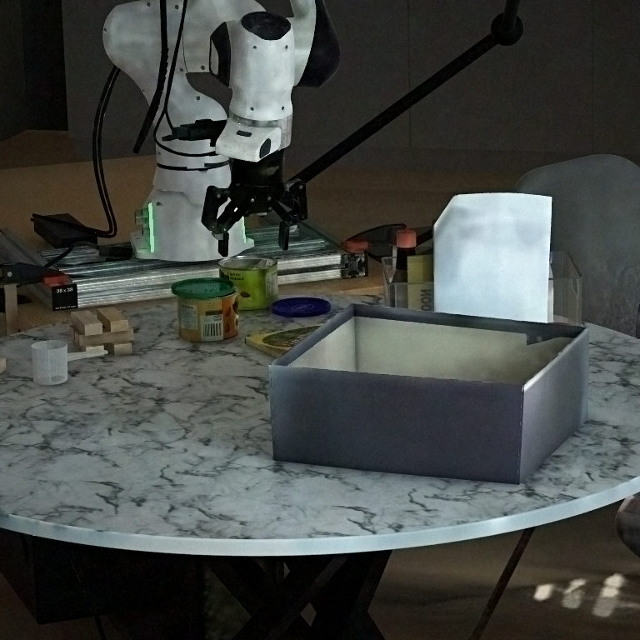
What depth would a depth sensor at the camera report for the dark grey box near (403, 380)? Tell me briefly. -> Depth: 2.76 meters.
Tell me how far into the scene the cloudy plastic scoop near (45, 359) sits, measured from the camera. Tell me briefly. -> Somewhere near 3.16 meters.
Guess how far pixel (578, 186) is from the lens. Tell me briefly. -> The camera is 4.12 meters from pixel (578, 186).
Report the depth value at the tin near (197, 313). Tell me briefly. -> About 3.35 meters.
How far into the scene is the blue lid near (303, 304), counting from the camera? Tell me briefly. -> Its depth is about 3.52 meters.
How far apart, point to point, are the dark grey box near (403, 380) and the tin near (197, 313)? Tell me briefly. -> approx 0.65 meters
Which is closer to the camera if you compare pixel (510, 447) and pixel (198, 174)? Tell me briefly. -> Pixel (510, 447) is nearer.
